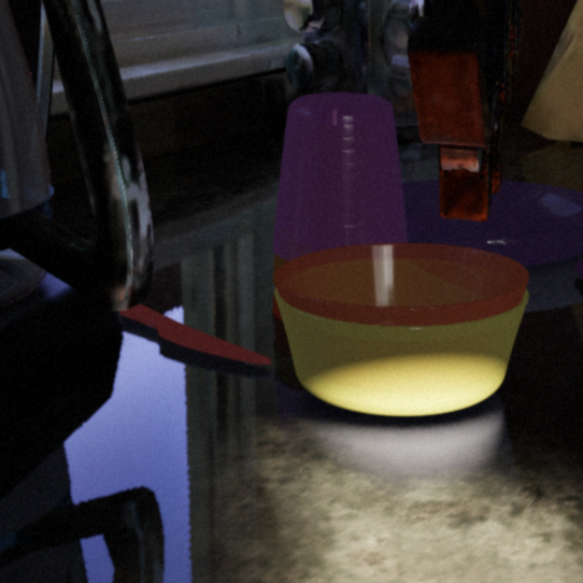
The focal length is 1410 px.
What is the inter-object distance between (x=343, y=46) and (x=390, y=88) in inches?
2.34

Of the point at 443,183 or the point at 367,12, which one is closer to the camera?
the point at 443,183

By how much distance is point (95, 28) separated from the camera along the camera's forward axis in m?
0.617

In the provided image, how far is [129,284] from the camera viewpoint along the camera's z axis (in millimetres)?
632

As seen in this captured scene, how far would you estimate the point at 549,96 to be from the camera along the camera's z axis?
1.292 metres

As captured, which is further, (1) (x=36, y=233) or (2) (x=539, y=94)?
(2) (x=539, y=94)

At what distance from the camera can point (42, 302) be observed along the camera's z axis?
0.683 m

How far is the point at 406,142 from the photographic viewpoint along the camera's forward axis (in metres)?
1.314

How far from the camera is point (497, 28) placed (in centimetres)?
56.3

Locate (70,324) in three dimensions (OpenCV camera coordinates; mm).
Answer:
(-109, 16, 700)

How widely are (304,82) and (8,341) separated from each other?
0.733 meters

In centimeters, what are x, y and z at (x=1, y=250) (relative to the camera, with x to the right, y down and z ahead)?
(-13.4, -1.9, 65.3)

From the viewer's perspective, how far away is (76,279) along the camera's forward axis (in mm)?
642

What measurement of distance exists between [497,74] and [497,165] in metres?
0.063

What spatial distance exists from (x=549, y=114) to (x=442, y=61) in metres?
0.792

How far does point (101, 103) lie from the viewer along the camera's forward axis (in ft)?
2.017

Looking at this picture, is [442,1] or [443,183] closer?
[442,1]
